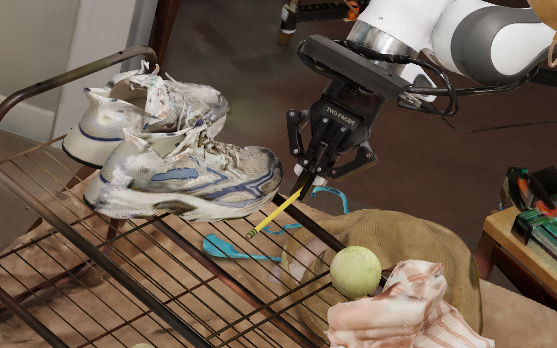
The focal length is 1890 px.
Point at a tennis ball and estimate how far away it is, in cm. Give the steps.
Pixel: (355, 266)
Edge pixels: (329, 271), (381, 271)
Apparent span = 381 - 329 = 52 px
Real span ≈ 6.4 cm
Distance = focal length · real span / apparent span = 1890 · 6.4 / 52 = 232.6 cm
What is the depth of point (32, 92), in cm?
236.9
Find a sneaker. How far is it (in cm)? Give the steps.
Pixel: (230, 176)
Edge pixels: (181, 218), (186, 112)
Apparent span = √((186 - 181)² + (218 - 112)²) = 106 px
Real span ≈ 13.5 cm
Distance = focal length · real span / apparent span = 1890 · 13.5 / 106 = 240.7 cm
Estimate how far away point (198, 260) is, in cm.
261.4
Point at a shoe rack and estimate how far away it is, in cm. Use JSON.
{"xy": [43, 333], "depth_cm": 241.7}
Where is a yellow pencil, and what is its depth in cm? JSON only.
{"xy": [273, 215], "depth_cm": 229.1}
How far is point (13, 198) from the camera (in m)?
4.092
